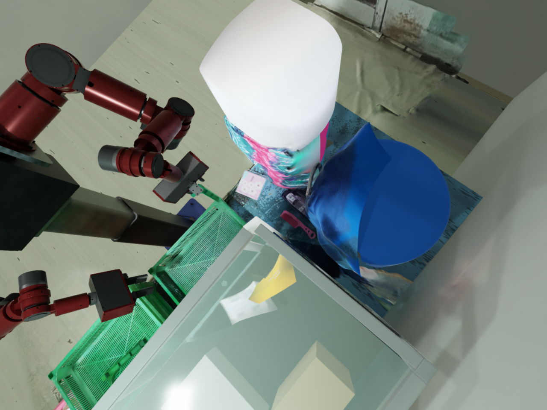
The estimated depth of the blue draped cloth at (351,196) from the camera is 672 millimeters.
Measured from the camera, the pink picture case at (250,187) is 1104 millimeters away.
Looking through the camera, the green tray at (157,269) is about 1050 millimeters away.
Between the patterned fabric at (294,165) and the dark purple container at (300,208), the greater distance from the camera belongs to the dark purple container.
